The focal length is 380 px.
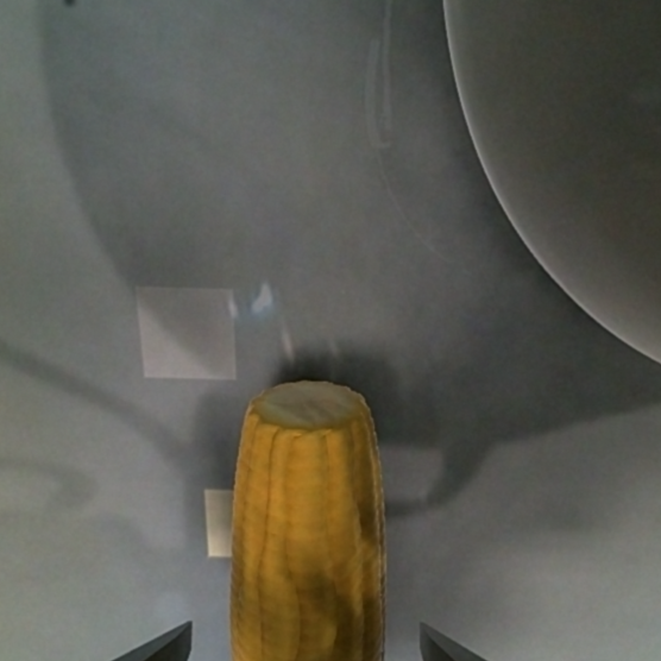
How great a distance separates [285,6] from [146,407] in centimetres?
14.1

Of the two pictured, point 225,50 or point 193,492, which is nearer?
point 225,50

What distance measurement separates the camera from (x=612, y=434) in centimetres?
14.9

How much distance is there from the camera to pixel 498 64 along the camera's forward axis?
0.228 ft

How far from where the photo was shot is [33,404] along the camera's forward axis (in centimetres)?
14.6

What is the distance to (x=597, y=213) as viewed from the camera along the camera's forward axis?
0.07m

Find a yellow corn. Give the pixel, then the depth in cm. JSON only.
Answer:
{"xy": [279, 510], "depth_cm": 10.3}

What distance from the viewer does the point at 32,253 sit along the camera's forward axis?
0.13m

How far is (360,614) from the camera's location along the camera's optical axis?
115mm

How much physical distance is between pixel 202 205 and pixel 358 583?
0.12 metres

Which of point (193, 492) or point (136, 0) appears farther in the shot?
point (193, 492)

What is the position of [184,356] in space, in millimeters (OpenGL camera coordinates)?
(-53, -9, -140)

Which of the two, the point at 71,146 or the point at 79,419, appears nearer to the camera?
the point at 71,146

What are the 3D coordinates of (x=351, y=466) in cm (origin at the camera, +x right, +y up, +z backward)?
(0.6, -3.6, -10.5)

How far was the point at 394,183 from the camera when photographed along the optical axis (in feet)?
0.40

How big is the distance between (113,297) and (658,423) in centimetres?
20.5

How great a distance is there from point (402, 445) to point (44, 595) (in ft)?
0.56

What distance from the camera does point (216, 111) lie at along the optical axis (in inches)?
4.59
